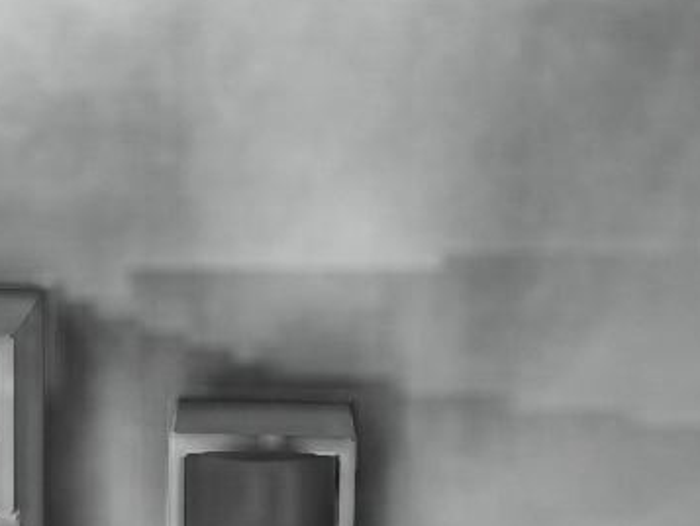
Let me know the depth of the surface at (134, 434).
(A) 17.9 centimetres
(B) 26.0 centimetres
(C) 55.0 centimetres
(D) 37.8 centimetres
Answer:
(A) 17.9 centimetres
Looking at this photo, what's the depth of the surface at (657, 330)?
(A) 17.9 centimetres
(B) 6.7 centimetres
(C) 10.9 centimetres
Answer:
(A) 17.9 centimetres
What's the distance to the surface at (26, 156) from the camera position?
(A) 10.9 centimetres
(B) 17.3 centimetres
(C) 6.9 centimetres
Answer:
(B) 17.3 centimetres
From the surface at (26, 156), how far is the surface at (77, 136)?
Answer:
0.6 centimetres.
